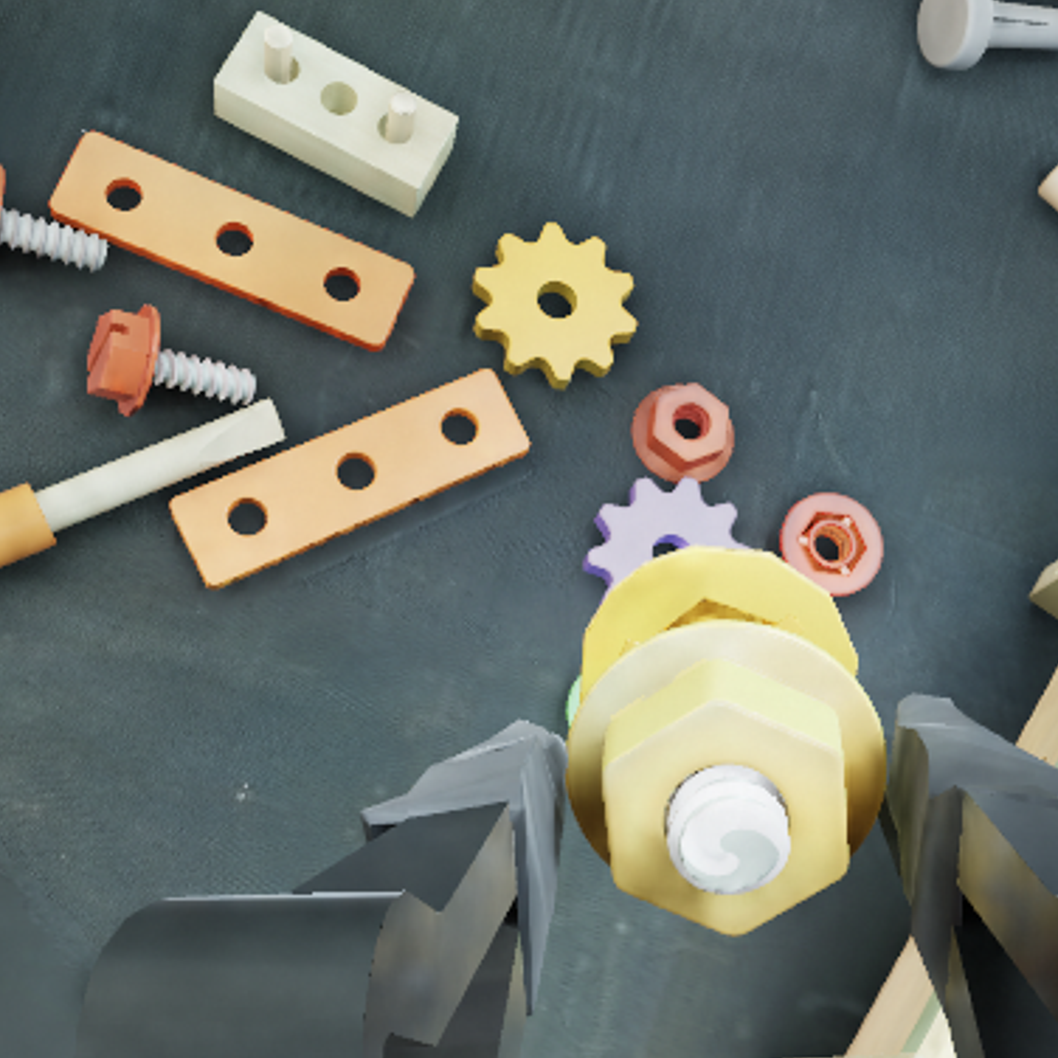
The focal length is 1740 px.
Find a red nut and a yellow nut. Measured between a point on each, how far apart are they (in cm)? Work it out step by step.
Red nut: pixel (853, 578), depth ≈ 56.2 cm
Yellow nut: pixel (744, 676), depth ≈ 17.7 cm
Difference across the image ≈ 5.4 cm
Depth difference = 56.2 − 17.7 = 38.5 cm
Total distance = √(difference across the image² + depth difference²) = √(5.4² + 38.5²) = 38.9 cm
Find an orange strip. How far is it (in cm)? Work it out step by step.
Pixel: (291, 254)
Edge pixels: (65, 171), (399, 312)
Size in the image = √((399 − 65)² + (312 − 171)²) = 363 px
True size ≈ 11.0 cm
Distance = focal length × true size / size in the image = 1740 × 11.0 / 363 = 52.7 cm
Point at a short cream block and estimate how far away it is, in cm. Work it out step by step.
Pixel: (257, 97)
Edge pixels: (228, 58), (438, 170)
Size in the image = √((438 − 228)² + (170 − 58)²) = 238 px
True size ≈ 7.3 cm
Distance = focal length × true size / size in the image = 1740 × 7.3 / 238 = 53.4 cm
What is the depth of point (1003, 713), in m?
0.578
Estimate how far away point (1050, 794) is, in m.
0.158
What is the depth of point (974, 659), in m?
0.580
